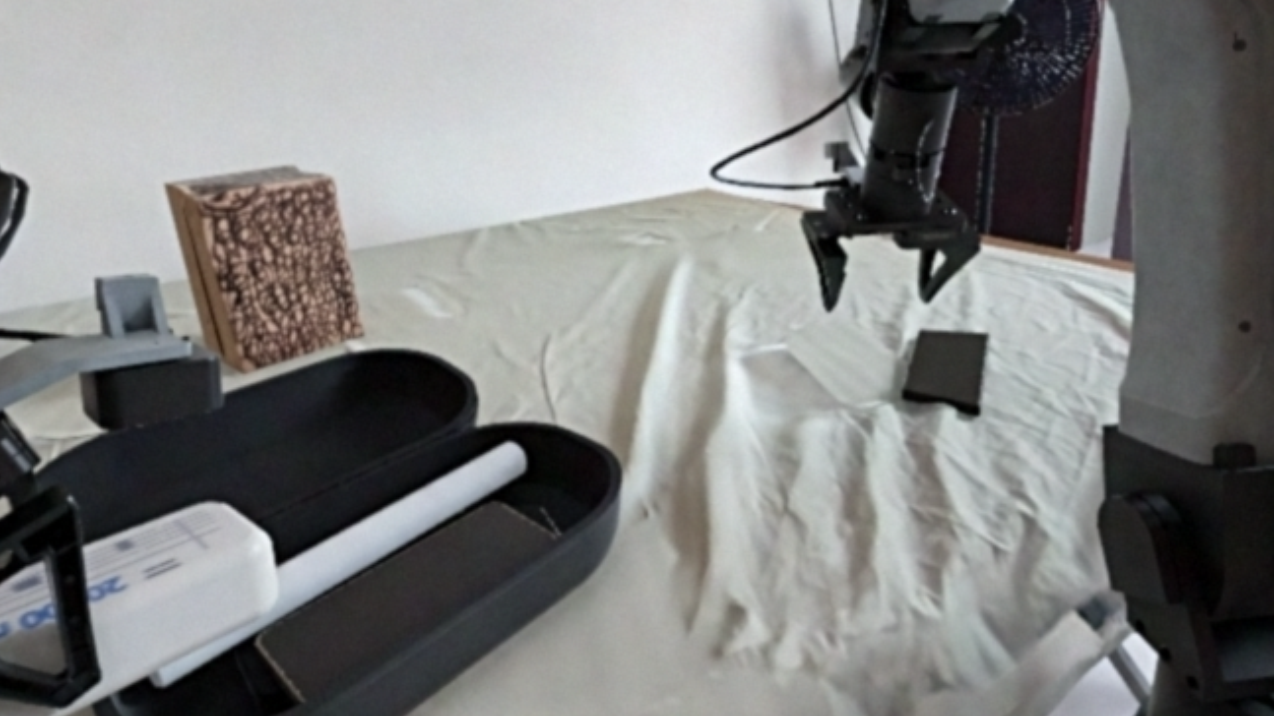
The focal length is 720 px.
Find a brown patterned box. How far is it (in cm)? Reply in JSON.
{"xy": [249, 229], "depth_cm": 78.5}
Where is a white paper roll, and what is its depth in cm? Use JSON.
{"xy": [337, 559], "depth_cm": 43.4}
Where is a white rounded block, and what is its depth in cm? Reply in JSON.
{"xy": [209, 563], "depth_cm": 30.3}
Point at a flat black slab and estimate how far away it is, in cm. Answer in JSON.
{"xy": [932, 358], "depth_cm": 73.5}
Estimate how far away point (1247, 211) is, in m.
0.251
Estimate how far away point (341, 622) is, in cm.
39.9
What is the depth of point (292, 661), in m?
0.374
